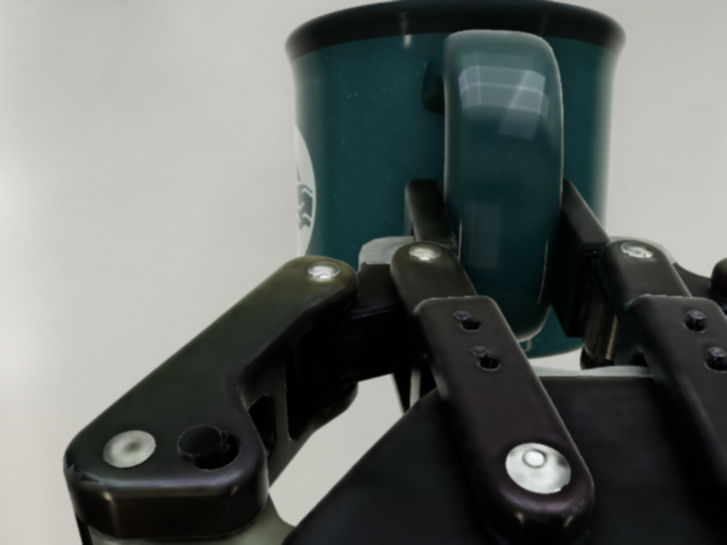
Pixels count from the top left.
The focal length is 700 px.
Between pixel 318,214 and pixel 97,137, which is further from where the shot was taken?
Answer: Pixel 97,137, I'd say.
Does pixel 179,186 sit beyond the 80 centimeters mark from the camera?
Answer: No
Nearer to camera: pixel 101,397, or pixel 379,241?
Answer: It looks like pixel 379,241 is nearer.
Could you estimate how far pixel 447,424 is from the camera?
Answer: About 8.7 centimeters from the camera.
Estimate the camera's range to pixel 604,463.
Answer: Estimated at 8.2 centimeters.
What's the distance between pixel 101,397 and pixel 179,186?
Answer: Best guess: 11.8 centimeters.
